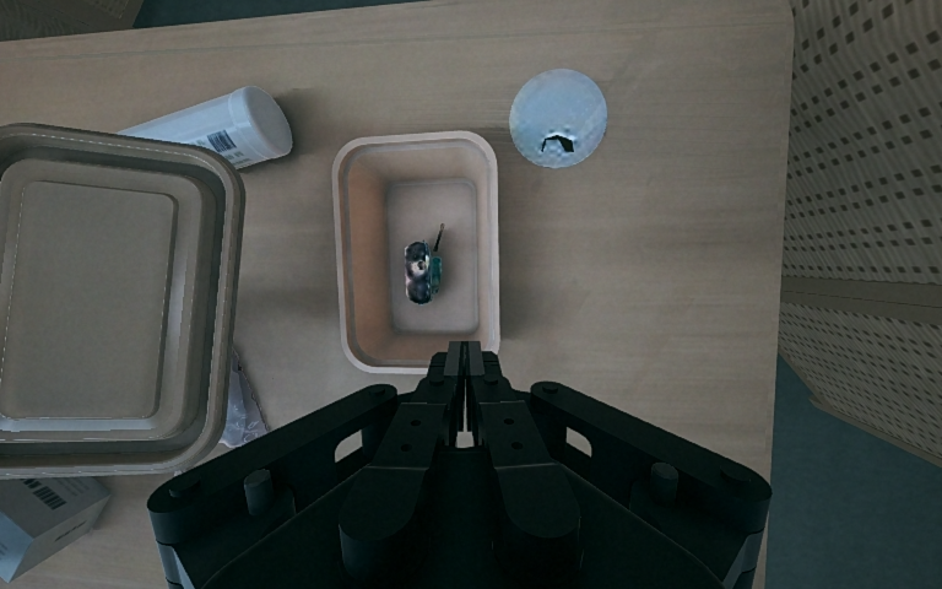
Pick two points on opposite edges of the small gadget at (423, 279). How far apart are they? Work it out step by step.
Actual size ~ 4.7 cm
Opposite edges: (423, 242), (423, 304)
Apparent size = 304 - 242 = 62 px
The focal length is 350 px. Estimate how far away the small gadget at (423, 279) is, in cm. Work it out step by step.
Distance = focal length * actual size / apparent size = 350 * 4.7 / 62 = 26.5 cm
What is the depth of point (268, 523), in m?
0.071
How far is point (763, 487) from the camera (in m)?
0.069
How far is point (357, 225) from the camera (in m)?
0.272
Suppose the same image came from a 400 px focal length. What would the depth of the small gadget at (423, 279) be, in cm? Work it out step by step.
Distance = focal length * actual size / apparent size = 400 * 4.7 / 62 = 30.3 cm
